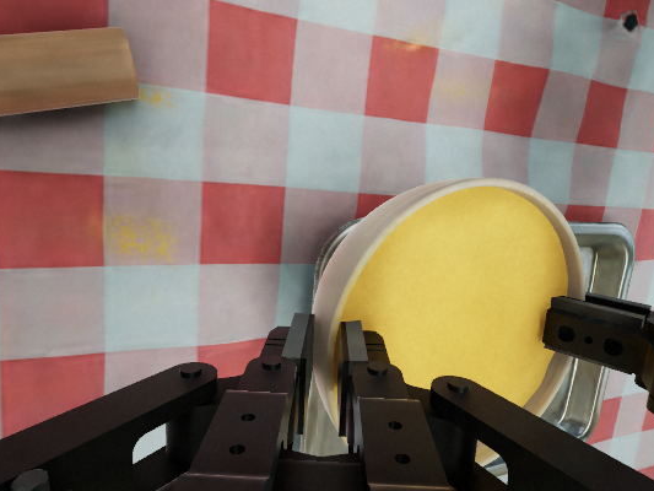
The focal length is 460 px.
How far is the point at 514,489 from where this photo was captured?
0.088 m

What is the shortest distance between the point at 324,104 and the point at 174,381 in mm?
163

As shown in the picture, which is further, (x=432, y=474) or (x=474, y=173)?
(x=474, y=173)

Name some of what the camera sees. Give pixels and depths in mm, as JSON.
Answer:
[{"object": "brown wooden rolling pin", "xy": [85, 73], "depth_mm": 162}]

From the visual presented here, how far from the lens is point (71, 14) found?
178mm

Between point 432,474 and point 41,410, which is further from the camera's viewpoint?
point 41,410

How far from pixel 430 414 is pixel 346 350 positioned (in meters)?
0.030

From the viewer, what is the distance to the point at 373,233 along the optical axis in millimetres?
145

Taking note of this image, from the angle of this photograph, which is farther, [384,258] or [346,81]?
[346,81]

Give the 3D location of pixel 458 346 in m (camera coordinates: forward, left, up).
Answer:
(0.176, -0.050, -0.038)

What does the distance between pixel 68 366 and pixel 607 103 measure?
1.156 ft

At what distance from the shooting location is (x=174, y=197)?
0.206m

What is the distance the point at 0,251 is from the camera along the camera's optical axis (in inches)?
7.31

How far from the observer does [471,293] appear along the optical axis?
0.171 metres

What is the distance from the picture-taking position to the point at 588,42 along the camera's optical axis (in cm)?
28.7

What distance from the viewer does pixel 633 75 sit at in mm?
311

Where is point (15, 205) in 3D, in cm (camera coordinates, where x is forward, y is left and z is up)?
(18.3, 12.3, 1.6)

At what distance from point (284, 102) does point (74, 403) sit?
16.7cm
